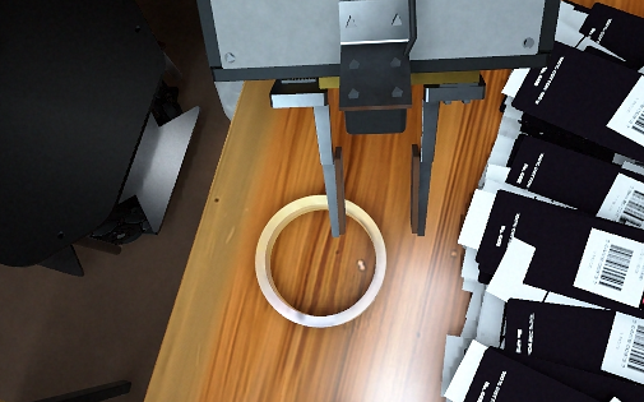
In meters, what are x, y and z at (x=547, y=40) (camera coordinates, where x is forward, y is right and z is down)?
(0.208, 0.089, -0.063)

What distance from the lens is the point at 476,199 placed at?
335 mm

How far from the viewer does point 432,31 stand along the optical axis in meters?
0.210

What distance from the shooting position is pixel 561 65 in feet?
1.083

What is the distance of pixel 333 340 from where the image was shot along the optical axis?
0.346 m

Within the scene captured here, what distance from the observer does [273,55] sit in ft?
0.722

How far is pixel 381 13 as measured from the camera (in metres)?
0.206

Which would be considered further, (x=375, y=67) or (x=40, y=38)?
(x=40, y=38)

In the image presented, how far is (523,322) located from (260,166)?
20.1cm

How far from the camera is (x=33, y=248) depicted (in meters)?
0.861

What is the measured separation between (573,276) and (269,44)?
0.723 ft

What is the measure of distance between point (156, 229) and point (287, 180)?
2.424 ft

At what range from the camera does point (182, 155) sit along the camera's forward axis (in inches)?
42.18

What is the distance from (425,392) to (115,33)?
0.850 meters

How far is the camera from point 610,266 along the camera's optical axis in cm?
30.3

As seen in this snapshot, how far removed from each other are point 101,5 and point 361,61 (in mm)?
901

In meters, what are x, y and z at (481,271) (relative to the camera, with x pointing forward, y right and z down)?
(0.323, 0.098, 0.043)

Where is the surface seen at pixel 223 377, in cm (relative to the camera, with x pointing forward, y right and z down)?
(34.9, -6.5, 11.7)

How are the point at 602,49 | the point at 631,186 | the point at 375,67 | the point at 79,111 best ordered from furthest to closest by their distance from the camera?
the point at 79,111, the point at 602,49, the point at 631,186, the point at 375,67

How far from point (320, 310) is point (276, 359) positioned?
0.043m

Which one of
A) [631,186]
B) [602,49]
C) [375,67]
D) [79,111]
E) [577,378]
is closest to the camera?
[375,67]

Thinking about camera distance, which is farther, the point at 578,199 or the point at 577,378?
the point at 578,199
